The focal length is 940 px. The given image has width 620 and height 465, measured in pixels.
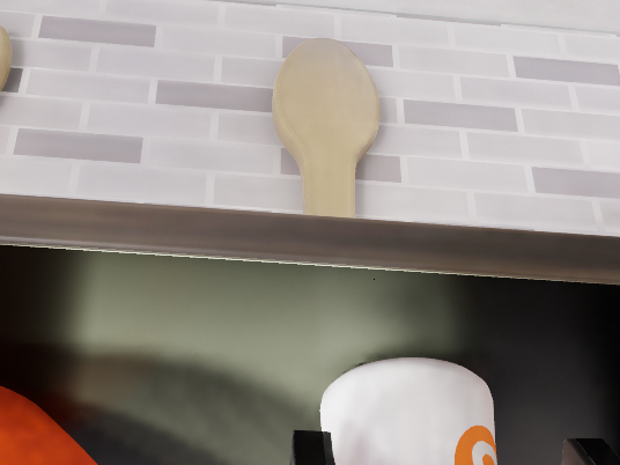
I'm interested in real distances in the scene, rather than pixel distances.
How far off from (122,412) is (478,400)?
0.077m

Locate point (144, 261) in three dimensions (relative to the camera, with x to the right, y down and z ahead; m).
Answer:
(-0.027, 0.005, 0.155)

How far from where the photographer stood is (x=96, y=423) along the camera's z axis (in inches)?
8.12

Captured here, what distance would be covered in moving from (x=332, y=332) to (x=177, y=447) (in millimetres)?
64

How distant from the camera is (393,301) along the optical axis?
0.542 ft

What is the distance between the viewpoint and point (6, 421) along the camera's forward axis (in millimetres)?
170

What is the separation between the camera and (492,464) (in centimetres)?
17.4

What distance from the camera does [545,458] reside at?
0.223 m

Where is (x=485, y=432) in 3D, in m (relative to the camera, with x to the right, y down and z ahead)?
(0.033, 0.038, 0.176)

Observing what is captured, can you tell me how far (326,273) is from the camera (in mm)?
158

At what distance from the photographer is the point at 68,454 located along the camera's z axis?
174 mm

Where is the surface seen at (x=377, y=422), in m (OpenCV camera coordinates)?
(0.013, 0.035, 0.172)

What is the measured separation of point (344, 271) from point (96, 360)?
0.187 feet

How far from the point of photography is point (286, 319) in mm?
170

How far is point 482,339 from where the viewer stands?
17.6cm
